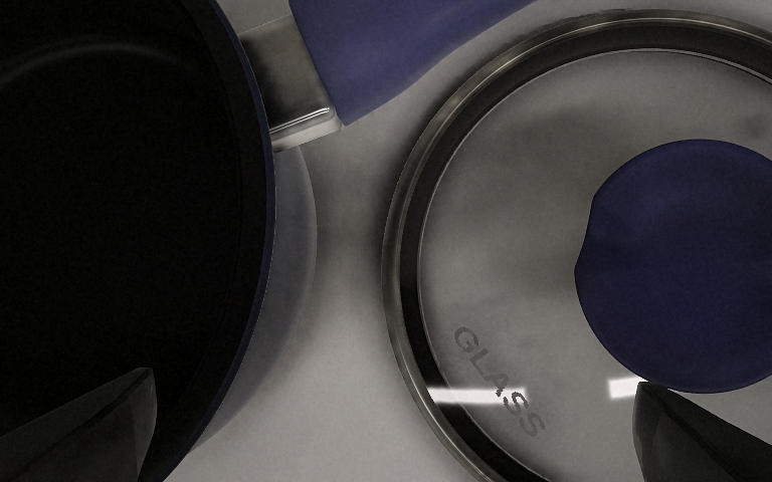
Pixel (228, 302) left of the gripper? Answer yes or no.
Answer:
yes
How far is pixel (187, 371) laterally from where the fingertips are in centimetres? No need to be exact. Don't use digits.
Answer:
seven centimetres to the left
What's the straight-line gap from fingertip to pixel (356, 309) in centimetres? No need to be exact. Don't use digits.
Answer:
eleven centimetres
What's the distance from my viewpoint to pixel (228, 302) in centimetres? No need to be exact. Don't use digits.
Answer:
fifteen centimetres
